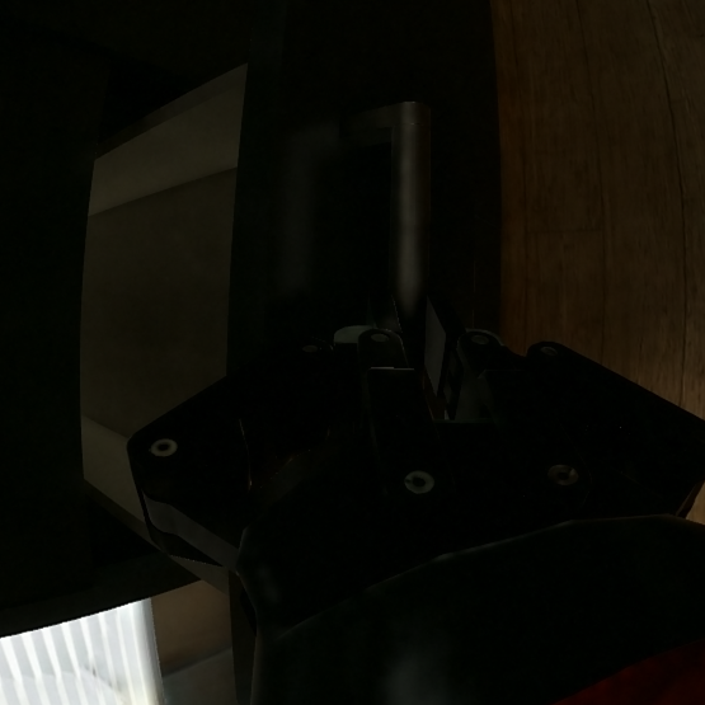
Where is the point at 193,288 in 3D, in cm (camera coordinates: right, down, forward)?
(-12.7, -5.0, 38.0)

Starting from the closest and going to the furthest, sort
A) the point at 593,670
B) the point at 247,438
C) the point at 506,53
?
the point at 593,670 < the point at 247,438 < the point at 506,53

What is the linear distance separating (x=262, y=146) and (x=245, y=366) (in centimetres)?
8.1

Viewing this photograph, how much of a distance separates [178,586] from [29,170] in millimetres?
275

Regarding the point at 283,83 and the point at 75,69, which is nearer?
the point at 283,83

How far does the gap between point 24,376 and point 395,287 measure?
19.4cm

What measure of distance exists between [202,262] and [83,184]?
0.15m

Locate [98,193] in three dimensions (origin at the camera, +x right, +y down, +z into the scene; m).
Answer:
(-0.246, -0.151, 0.416)

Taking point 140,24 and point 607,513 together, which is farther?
point 140,24

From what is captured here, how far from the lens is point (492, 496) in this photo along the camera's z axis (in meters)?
0.08

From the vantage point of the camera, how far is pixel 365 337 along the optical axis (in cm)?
12.6

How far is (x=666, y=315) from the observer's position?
0.66 metres

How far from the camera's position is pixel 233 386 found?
10.4cm

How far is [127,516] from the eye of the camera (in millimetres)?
286

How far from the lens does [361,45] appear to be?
0.18 m

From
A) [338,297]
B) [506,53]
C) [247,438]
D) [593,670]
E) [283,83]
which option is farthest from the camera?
[506,53]

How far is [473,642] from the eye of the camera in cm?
3.6

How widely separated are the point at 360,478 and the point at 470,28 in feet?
2.49

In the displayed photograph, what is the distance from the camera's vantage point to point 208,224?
1.205 ft

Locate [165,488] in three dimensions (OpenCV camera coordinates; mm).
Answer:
(-33, 25, 82)

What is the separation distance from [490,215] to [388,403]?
0.65 meters

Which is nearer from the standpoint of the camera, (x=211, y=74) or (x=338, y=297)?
(x=338, y=297)

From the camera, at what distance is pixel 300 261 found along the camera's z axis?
0.531 feet
